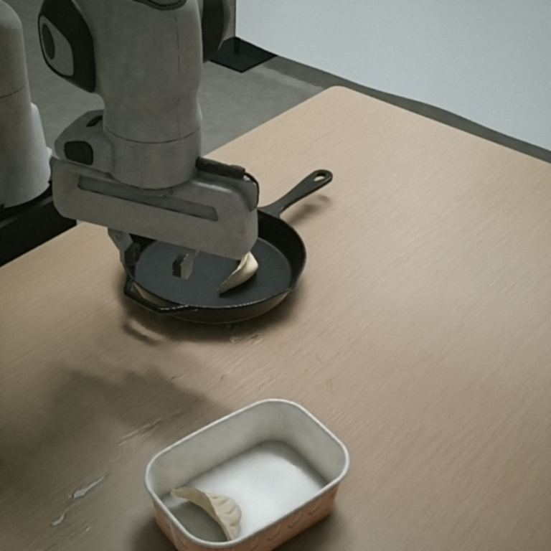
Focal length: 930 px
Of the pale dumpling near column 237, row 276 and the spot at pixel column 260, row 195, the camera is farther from the spot at pixel column 260, row 195.
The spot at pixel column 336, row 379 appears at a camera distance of 95.6cm.
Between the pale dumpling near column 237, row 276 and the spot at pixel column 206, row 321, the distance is 7.0cm.
